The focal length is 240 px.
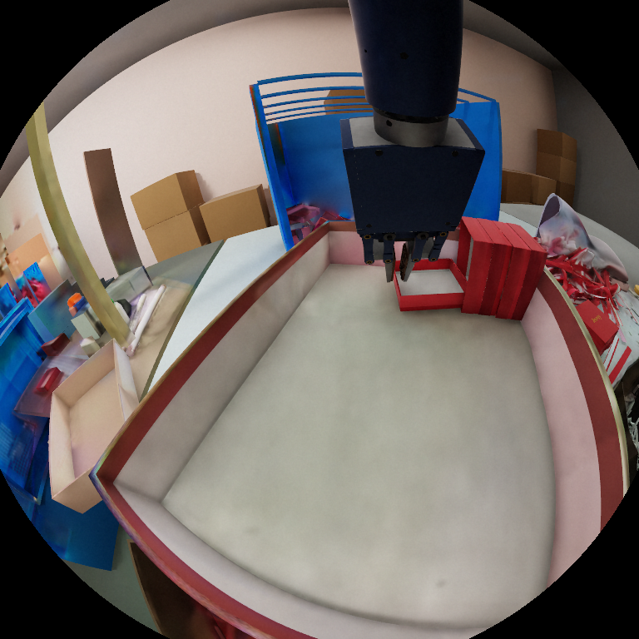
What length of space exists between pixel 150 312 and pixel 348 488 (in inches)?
26.91

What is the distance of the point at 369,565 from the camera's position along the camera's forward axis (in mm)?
89

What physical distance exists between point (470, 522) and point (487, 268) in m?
0.228

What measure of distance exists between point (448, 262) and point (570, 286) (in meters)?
0.419

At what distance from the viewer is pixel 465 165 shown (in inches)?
3.99

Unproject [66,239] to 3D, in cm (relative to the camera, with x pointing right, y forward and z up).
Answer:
(-51.2, 28.0, 16.3)

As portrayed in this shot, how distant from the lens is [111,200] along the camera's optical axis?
29.59 inches

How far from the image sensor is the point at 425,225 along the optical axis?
16.1cm

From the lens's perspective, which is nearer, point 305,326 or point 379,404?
point 379,404

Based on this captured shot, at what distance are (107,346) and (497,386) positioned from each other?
684mm

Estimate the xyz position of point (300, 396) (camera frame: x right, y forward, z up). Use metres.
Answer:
(-0.016, 0.204, -0.067)

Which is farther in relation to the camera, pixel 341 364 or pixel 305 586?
pixel 341 364

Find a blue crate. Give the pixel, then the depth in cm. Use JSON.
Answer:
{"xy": [308, 170], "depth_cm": 72.3}

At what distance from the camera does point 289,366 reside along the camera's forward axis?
0.765 ft

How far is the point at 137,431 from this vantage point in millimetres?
119

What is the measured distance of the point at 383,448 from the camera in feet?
0.506

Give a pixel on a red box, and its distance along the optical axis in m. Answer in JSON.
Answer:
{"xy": [530, 283], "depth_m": 0.189}

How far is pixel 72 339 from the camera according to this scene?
61.3cm

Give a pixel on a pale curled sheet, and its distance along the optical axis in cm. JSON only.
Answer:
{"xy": [568, 222], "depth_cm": 33.7}

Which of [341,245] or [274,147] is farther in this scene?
[274,147]
